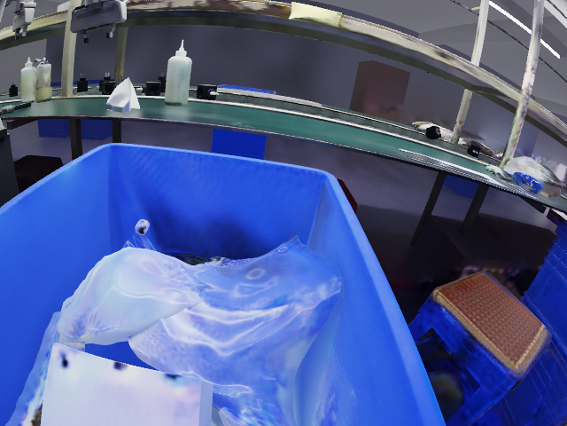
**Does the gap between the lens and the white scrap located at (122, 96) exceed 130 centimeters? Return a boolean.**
False

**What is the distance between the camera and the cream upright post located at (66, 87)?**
80.8 centimeters.

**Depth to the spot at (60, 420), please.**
12.4 centimeters.

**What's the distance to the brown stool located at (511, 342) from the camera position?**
42.1 centimeters.

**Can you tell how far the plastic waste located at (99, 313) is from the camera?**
26.2 centimeters.

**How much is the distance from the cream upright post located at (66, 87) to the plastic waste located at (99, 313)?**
108.6 centimeters.

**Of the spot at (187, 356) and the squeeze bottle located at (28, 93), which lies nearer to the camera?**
The spot at (187, 356).

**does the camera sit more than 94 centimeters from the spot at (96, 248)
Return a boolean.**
False

